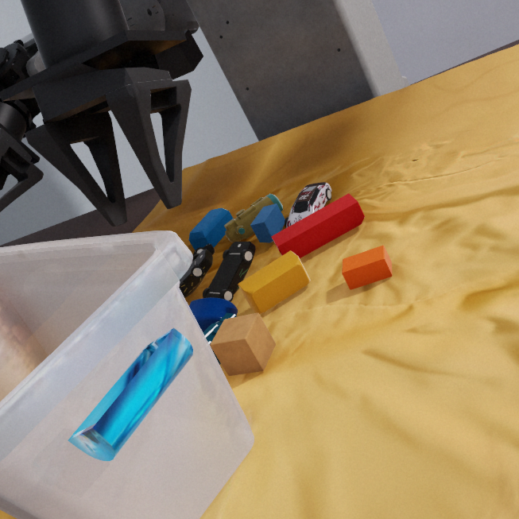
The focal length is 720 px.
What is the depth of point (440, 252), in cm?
51.8
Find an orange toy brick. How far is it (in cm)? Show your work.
Pixel: (380, 265)
Opposite edges: (343, 275), (390, 259)
Size in pixels = sqrt((390 - 343)^2 + (275 - 259)^2) = 50 px
True size: about 3.7 cm
Distance = focal length * true size / size in pixels = 720 * 3.7 / 50 = 53.3 cm
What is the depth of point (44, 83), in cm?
43.2
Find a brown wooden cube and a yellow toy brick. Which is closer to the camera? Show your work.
Brown wooden cube: pixel (252, 354), depth: about 49.3 cm
Yellow toy brick: pixel (276, 277), depth: about 55.7 cm
Comparison: 49.3 < 55.7
Answer: brown wooden cube
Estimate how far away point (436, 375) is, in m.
0.415
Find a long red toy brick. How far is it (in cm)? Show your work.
Pixel: (318, 225)
Opposite edges: (279, 250), (359, 206)
Size in pixels = sqrt((359 - 279)^2 + (250 - 206)^2) = 91 px
True size: about 7.6 cm
Distance = focal length * true size / size in pixels = 720 * 7.6 / 91 = 60.1 cm
